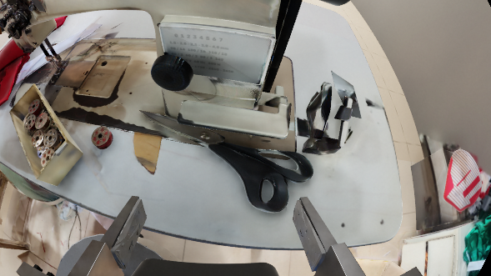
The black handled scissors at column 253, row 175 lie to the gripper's right.
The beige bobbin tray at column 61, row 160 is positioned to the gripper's left.
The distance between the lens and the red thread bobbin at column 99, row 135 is two hundred ten millimetres.
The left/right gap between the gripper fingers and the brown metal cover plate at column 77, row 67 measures two hundred fifty-two millimetres left.
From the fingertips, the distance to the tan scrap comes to one hundred forty-eight millimetres.
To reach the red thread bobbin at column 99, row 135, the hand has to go left.
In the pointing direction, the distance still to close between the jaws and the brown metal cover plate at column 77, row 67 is two hundred thirteen millimetres.
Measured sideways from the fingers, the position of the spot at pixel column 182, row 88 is thirty-four millimetres left.
